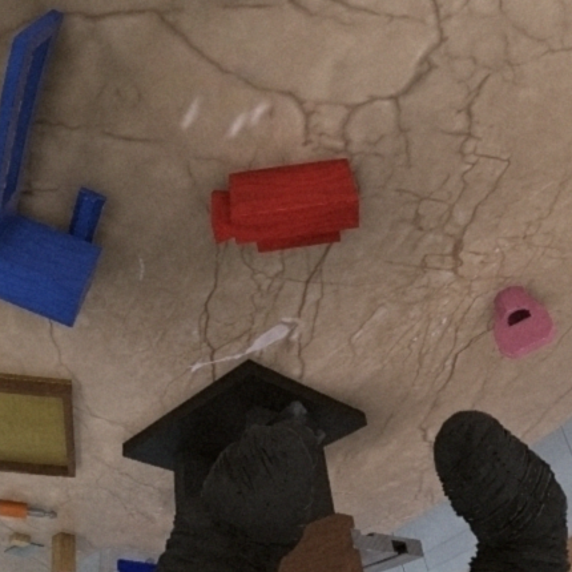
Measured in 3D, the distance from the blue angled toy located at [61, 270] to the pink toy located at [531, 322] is 282 mm.
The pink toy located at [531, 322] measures 39 mm across.
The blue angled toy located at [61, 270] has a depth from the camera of 249 mm.
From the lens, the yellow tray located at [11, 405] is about 378 mm away.
